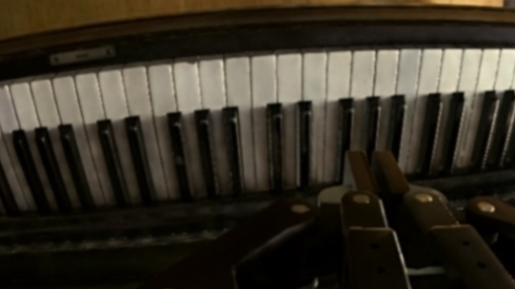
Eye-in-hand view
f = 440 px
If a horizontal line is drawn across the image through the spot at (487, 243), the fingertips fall above it.
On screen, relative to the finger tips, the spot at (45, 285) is lower.
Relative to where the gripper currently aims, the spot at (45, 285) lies 0.252 meters to the left and 0.160 meters down.
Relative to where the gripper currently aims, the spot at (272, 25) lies 0.044 meters to the left and 0.033 meters up.
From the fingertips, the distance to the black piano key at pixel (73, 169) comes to 0.341 meters.
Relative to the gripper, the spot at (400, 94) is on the right.
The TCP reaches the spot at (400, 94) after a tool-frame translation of 0.082 meters to the right, 0.038 meters down and 0.268 meters forward.
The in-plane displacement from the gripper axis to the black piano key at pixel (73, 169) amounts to 0.247 meters to the left and 0.091 meters down.
